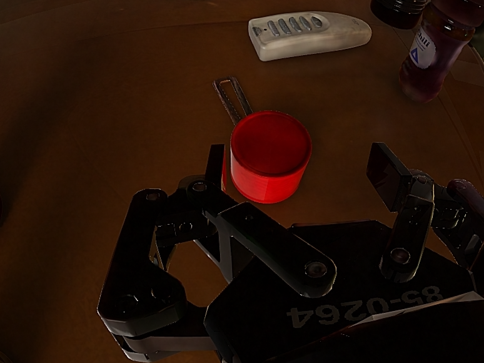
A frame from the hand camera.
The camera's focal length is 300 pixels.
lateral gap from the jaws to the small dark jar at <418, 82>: 0.128 m right
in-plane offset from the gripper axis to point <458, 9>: 0.125 m right and 0.094 m up
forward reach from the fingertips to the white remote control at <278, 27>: 0.141 m
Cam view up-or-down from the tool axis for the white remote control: up
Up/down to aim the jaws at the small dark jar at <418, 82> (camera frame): up
